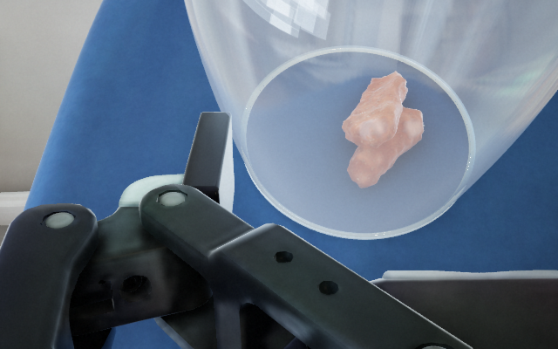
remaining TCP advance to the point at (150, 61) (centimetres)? around 5.1 cm
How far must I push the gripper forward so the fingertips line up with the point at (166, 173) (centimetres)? around 1.2 cm
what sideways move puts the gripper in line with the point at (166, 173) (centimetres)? 6.5 cm left
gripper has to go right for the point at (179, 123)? nope
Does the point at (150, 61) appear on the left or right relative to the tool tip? left
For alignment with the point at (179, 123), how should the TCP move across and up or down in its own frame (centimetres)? 6.3 cm left / 1.3 cm down
